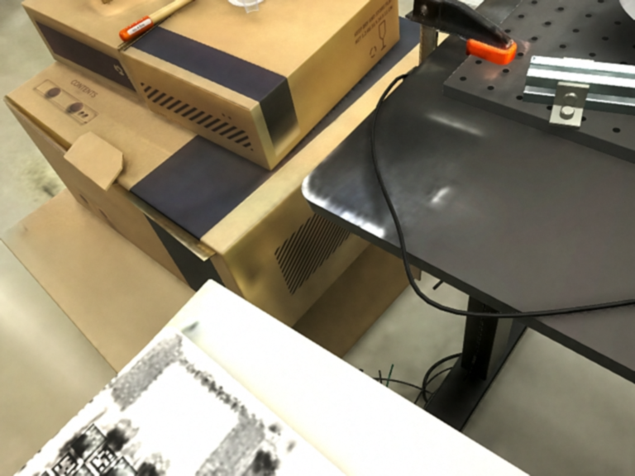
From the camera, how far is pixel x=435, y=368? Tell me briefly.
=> Roughly 47.0 inches.
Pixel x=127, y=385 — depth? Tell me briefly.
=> Roughly 17.1 inches.
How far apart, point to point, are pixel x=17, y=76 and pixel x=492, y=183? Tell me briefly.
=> It comes to 84.6 inches.
